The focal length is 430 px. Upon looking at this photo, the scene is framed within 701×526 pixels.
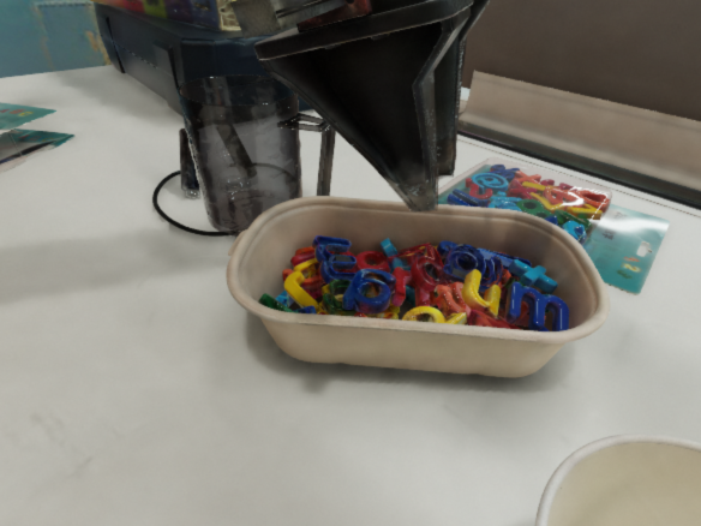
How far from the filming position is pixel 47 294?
273 millimetres

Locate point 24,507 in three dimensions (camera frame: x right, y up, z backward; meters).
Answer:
(-0.121, -0.092, -0.174)

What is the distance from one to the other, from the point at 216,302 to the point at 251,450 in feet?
0.34

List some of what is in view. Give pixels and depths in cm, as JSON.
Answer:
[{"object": "orange letter", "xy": [448, 306], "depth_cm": 21.5}, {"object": "blue letter", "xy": [381, 285], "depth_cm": 22.5}]

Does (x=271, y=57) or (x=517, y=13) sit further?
(x=517, y=13)

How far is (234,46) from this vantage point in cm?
47.2

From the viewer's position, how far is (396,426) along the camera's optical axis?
7.75 inches

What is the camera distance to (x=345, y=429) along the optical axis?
19.7 centimetres

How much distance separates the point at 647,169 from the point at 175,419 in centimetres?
51.1

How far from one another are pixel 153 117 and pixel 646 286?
540 mm

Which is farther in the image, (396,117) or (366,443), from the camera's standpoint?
(366,443)

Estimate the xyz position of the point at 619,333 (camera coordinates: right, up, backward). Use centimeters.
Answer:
(16.3, -4.2, -24.3)

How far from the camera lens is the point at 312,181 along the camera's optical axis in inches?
15.78

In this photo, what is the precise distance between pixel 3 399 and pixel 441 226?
0.779 ft

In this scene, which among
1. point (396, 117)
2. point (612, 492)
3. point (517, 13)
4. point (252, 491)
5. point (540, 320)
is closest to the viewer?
point (612, 492)

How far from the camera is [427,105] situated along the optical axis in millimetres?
138

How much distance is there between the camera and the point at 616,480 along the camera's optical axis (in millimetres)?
106

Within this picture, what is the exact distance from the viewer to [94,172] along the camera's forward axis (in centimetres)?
40.9
